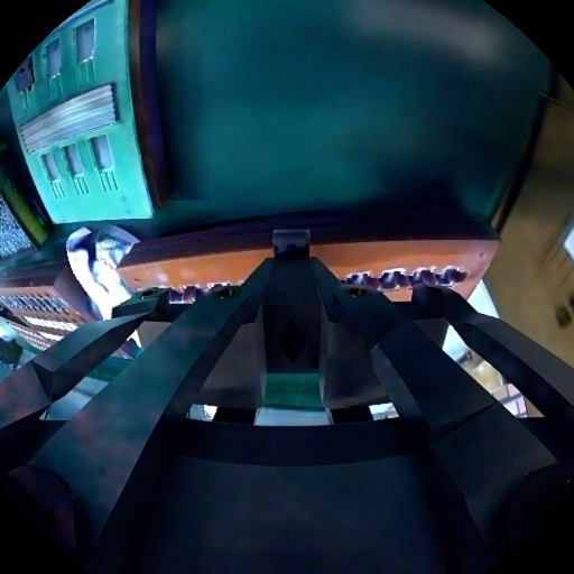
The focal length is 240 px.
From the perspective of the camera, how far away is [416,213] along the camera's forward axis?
155 mm

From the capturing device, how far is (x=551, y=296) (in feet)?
0.447

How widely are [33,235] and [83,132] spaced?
0.514ft

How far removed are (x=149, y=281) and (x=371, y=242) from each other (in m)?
0.157

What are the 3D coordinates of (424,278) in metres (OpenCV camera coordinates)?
(0.102, -0.006, 0.158)

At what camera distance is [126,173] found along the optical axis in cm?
11.1

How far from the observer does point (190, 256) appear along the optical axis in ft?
0.469

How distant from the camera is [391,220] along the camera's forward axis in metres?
0.146

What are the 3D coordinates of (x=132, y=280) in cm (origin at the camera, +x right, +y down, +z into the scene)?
(-12.1, -0.5, 16.1)

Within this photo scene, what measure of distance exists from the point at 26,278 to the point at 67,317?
0.084 metres

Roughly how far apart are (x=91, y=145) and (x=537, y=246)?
0.395 m

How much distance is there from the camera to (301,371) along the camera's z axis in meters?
0.064

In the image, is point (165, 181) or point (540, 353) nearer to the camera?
point (540, 353)

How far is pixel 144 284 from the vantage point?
0.164m

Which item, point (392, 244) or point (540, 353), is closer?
point (540, 353)

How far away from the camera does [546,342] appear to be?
5.50 inches

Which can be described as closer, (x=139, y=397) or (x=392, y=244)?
(x=139, y=397)

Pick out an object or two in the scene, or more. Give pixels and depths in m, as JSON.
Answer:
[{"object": "black tray", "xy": [39, 225], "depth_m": 0.151}, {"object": "green board", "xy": [118, 187], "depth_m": 0.118}, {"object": "brown pad tray", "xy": [27, 293], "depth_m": 0.178}]
